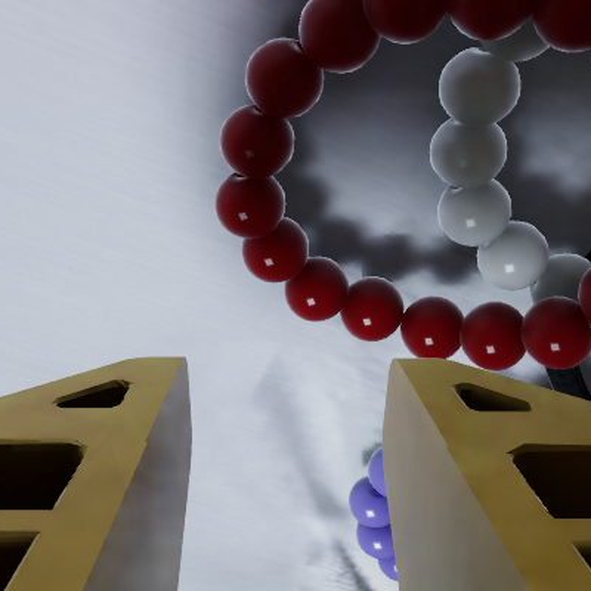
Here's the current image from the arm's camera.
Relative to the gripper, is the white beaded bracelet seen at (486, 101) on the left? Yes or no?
no

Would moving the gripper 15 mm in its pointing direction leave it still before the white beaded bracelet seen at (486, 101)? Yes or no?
yes

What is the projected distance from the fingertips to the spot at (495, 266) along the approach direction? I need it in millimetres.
roughly 35 mm

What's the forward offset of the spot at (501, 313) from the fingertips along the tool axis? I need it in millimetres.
roughly 31 mm

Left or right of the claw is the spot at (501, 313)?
right

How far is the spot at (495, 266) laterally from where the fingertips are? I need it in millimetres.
right by 31 mm

